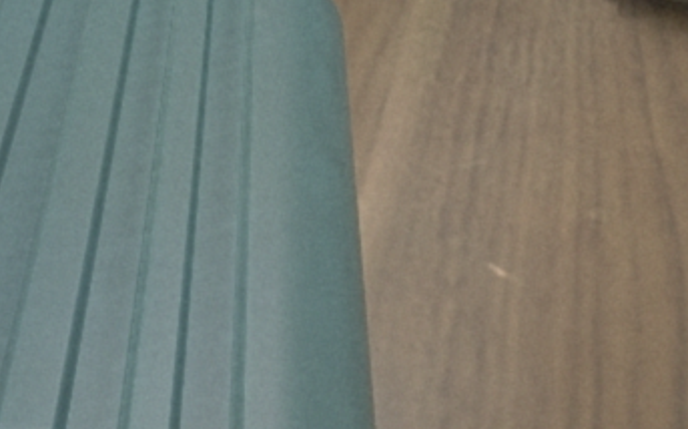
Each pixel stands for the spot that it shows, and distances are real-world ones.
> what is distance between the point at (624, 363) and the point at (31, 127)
Roughly 10.9 centimetres.
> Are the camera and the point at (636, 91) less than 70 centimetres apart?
yep
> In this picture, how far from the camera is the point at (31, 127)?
14.3 centimetres, roughly.
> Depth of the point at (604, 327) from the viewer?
The camera is 20.7 centimetres from the point at (604, 327).
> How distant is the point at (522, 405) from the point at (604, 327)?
It's about 2.7 centimetres.
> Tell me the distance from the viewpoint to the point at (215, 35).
Close to 16.7 centimetres.
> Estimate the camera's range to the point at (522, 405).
Somewhere near 18.9 centimetres.
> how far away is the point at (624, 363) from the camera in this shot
Its depth is about 20.1 centimetres.
